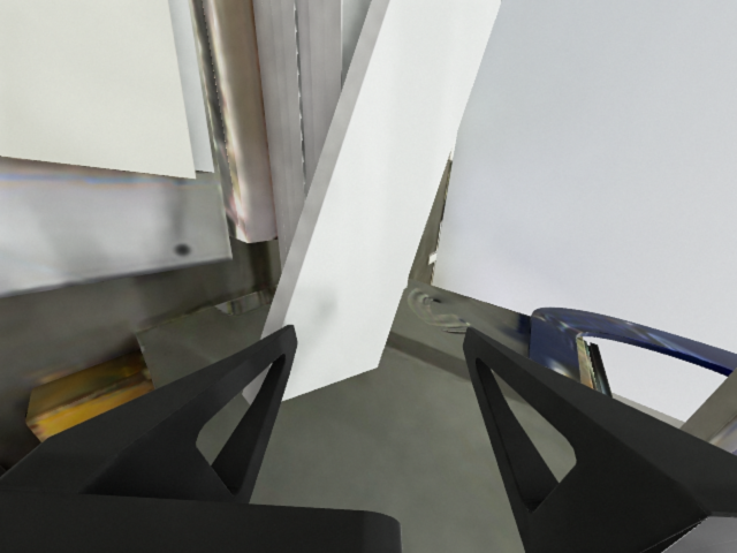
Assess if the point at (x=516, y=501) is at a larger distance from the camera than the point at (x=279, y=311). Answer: no
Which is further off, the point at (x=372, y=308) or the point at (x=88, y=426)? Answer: the point at (x=372, y=308)
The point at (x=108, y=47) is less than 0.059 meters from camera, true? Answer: no
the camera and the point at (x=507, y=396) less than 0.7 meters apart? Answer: yes
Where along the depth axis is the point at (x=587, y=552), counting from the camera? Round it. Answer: 0.05 meters
